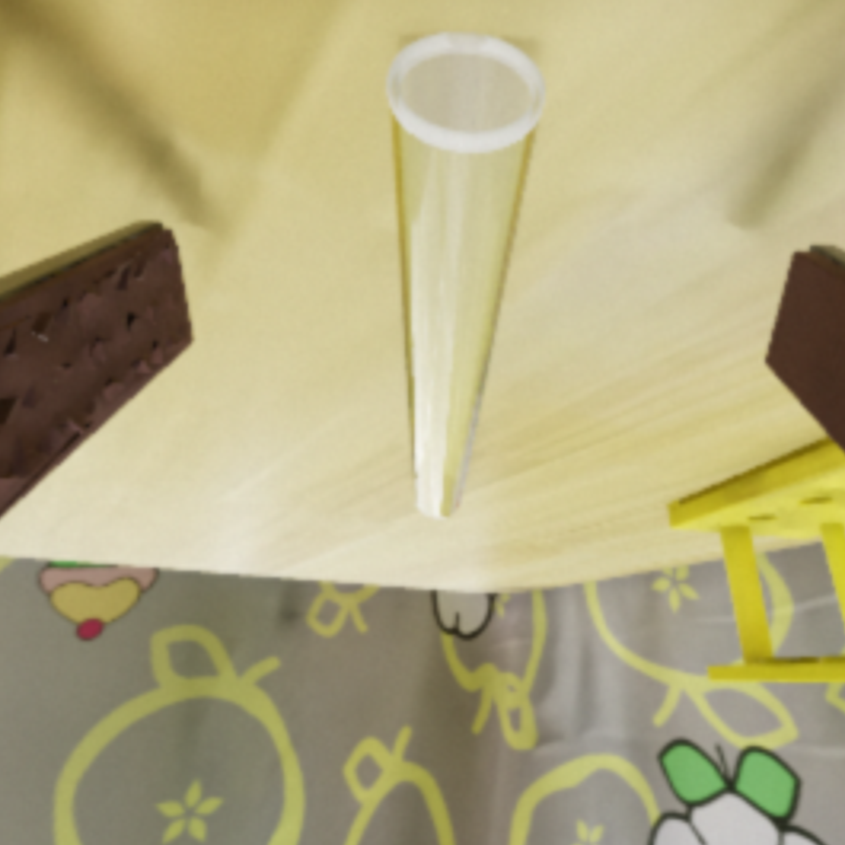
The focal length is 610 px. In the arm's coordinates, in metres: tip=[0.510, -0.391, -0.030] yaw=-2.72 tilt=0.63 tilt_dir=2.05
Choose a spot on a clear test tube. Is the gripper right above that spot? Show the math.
Clear test tube: pixel (451, 106)
Where the gripper would land: (482, 278)
Gap right in the picture ~ -0.004 m
Gap up in the picture ~ 0.020 m
Picture right, in the arm's axes = (cos(yaw), sin(yaw)) = (cos(-2.72), sin(-2.72)) = (-0.912, -0.409)
Picture up, in the arm's axes = (-sin(yaw), cos(yaw)) = (0.409, -0.912)
Move = gap right * picture right + gap up * picture up = -0.004 * (-0.912, -0.409) + 0.020 * (0.409, -0.912) = (0.012, -0.017) m
New position = tip + move = (0.510, -0.391) + (0.012, -0.017) = (0.522, -0.408) m
Distance to move = sqrt(0.012**2 + (-0.017)**2) = 0.021 m
Lined up (within 0.02 m)? 0.021 >= 0.02, so no
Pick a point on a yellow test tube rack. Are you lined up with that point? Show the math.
Yellow test tube rack: pixel (760, 502)
Where the gripper would land: (482, 278)
Gap right in the picture ~ 0.117 m
Gap up in the picture ~ -0.167 m
Picture right, in the arm's axes = (cos(yaw), sin(yaw)) = (cos(-2.72), sin(-2.72)) = (-0.912, -0.409)
Picture up, in the arm's axes = (-sin(yaw), cos(yaw)) = (0.409, -0.912)
Move = gap right * picture right + gap up * picture up = 0.117 * (-0.912, -0.409) + (-0.167) * (0.409, -0.912) = (-0.175, 0.104) m
New position = tip + move = (0.510, -0.391) + (-0.175, 0.104) = (0.335, -0.287) m
Distance to move = sqrt((-0.175)**2 + 0.104**2) = 0.204 m
Lined up (within 0.02 m)? 0.204 >= 0.02, so no
